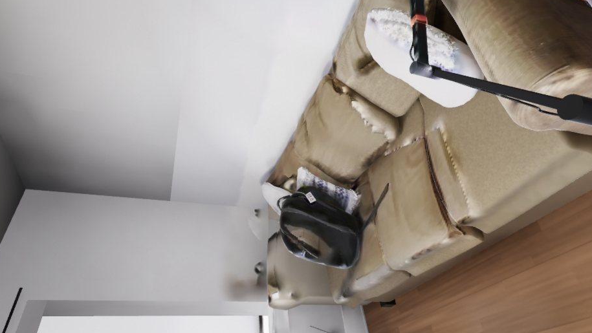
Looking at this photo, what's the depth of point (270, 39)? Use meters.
1.76 metres
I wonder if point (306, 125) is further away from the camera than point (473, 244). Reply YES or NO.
YES
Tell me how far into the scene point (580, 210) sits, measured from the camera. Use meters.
1.39 metres
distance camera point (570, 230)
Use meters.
1.41 metres
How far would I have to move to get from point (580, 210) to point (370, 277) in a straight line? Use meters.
0.90 metres
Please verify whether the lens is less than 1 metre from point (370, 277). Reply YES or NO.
NO
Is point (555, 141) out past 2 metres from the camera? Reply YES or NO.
NO
